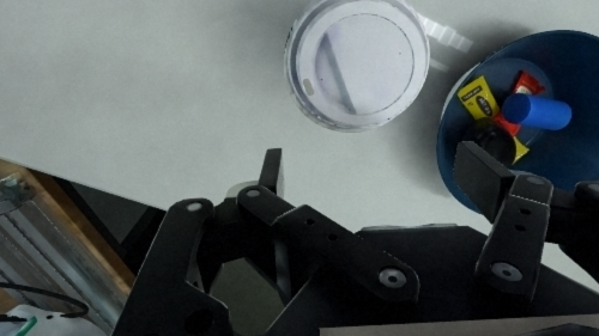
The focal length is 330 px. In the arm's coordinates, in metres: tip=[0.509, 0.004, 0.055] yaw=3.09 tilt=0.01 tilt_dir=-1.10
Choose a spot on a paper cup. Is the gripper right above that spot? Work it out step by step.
Paper cup: at (352, 130)
Where the gripper would land: (353, 123)
Offset right in the picture ~ 0.000 m
Offset up in the picture ~ -0.008 m
Picture right, in the arm's axes = (cos(yaw), sin(yaw)) = (cos(3.09), sin(3.09)) = (-0.999, 0.052)
Picture up, in the arm's axes = (-sin(yaw), cos(yaw)) = (-0.052, -0.999)
Move = offset right * picture right + offset up * picture up = 0.000 * (-0.999, 0.052) + (-0.008) * (-0.052, -0.999) = (0.000, 0.008) m
New position = tip + move = (0.509, 0.004) + (0.000, 0.008) = (0.509, 0.012) m
Distance to move = sqrt(0.000**2 + 0.008**2) = 0.008 m
Lined up (within 0.02 m)? 0.008 < 0.02, so yes
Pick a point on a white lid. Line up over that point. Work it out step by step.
White lid: at (375, 73)
Where the gripper would land: (353, 123)
Offset right in the picture ~ 0.012 m
Offset up in the picture ~ 0.034 m
Picture right, in the arm's axes = (cos(yaw), sin(yaw)) = (cos(3.09), sin(3.09)) = (-0.999, 0.052)
Picture up, in the arm's axes = (-sin(yaw), cos(yaw)) = (-0.052, -0.999)
Move = offset right * picture right + offset up * picture up = 0.012 * (-0.999, 0.052) + 0.034 * (-0.052, -0.999) = (-0.014, -0.033) m
New position = tip + move = (0.509, 0.004) + (-0.014, -0.033) = (0.495, -0.029) m
Distance to move = sqrt((-0.014)**2 + (-0.033)**2) = 0.036 m
Lined up already (within 0.02 m)? 0.036 >= 0.02, so no
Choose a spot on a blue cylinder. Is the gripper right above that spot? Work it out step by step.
Blue cylinder: at (527, 107)
Where the gripper would land: (353, 123)
Offset right in the picture ~ 0.169 m
Offset up in the picture ~ -0.016 m (measured in the arm's xy plane; from this camera angle, the point appears above the landing spot)
Picture right, in the arm's axes = (cos(yaw), sin(yaw)) = (cos(3.09), sin(3.09)) = (-0.999, 0.052)
Picture up, in the arm's axes = (-sin(yaw), cos(yaw)) = (-0.052, -0.999)
Move = offset right * picture right + offset up * picture up = 0.169 * (-0.999, 0.052) + (-0.016) * (-0.052, -0.999) = (-0.168, 0.025) m
New position = tip + move = (0.509, 0.004) + (-0.168, 0.025) = (0.341, 0.029) m
Distance to move = sqrt((-0.168)**2 + 0.025**2) = 0.170 m
Lined up (within 0.02 m)? 0.170 >= 0.02, so no
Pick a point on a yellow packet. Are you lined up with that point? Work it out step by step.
Yellow packet: at (476, 97)
Where the gripper would land: (353, 123)
Offset right in the picture ~ 0.139 m
Offset up in the picture ~ -0.016 m (measured in the arm's xy plane; from this camera angle, the point appears above the landing spot)
Picture right, in the arm's axes = (cos(yaw), sin(yaw)) = (cos(3.09), sin(3.09)) = (-0.999, 0.052)
Picture up, in the arm's axes = (-sin(yaw), cos(yaw)) = (-0.052, -0.999)
Move = offset right * picture right + offset up * picture up = 0.139 * (-0.999, 0.052) + (-0.016) * (-0.052, -0.999) = (-0.138, 0.023) m
New position = tip + move = (0.509, 0.004) + (-0.138, 0.023) = (0.371, 0.027) m
Distance to move = sqrt((-0.138)**2 + 0.023**2) = 0.140 m
Lined up (within 0.02 m)? 0.140 >= 0.02, so no
